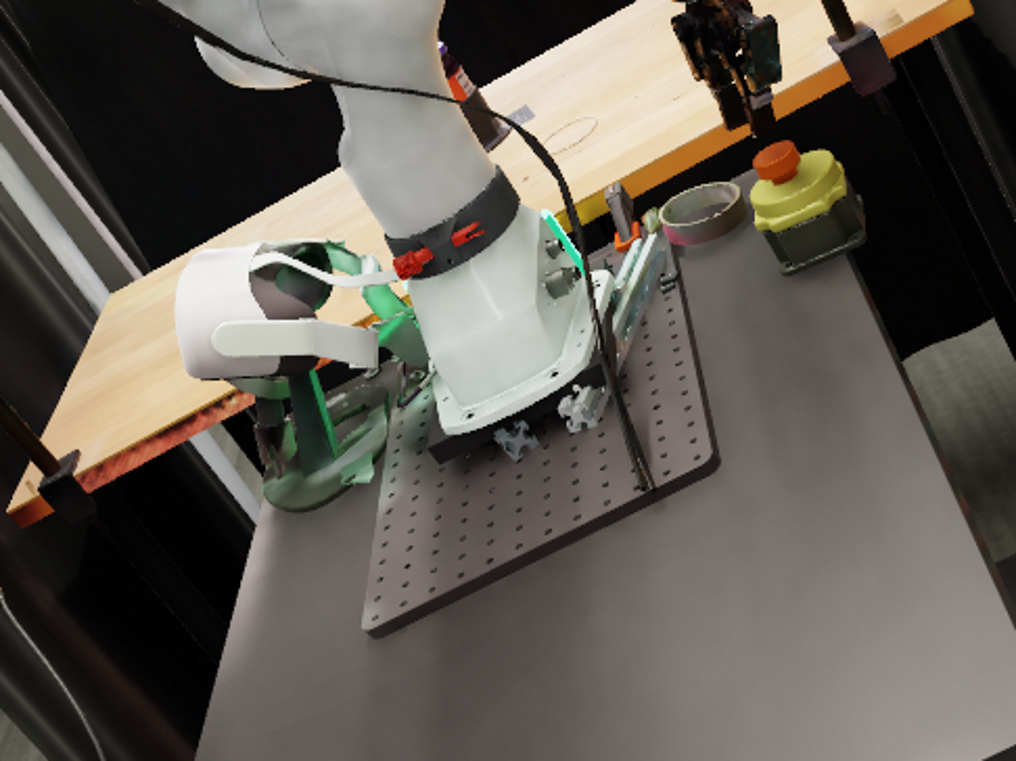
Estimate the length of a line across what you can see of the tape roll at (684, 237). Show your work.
Physical size ≈ 8.1 cm
Opposite edges: (665, 232), (741, 194)
Size in the image = √((741 - 665)² + (232 - 194)²) = 85 px
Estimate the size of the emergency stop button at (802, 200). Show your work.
Physical size ≈ 10.9 cm
Opposite edges: (775, 144), (831, 258)
Size in the image = √((831 - 775)² + (258 - 144)²) = 127 px
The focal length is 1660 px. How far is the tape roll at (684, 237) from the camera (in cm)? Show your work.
Distance = focal length × physical size / size in the image = 1660 × 8.1 / 85 = 158.2 cm
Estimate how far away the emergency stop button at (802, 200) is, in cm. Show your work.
Distance = focal length × physical size / size in the image = 1660 × 10.9 / 127 = 142.5 cm
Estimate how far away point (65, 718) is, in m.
1.826
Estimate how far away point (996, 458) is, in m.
2.541
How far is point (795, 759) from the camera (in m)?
0.940
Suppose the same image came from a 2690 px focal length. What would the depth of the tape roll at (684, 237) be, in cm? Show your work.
Distance = focal length × physical size / size in the image = 2690 × 8.1 / 85 = 256.3 cm
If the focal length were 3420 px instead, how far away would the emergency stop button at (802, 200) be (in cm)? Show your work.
Distance = focal length × physical size / size in the image = 3420 × 10.9 / 127 = 293.5 cm
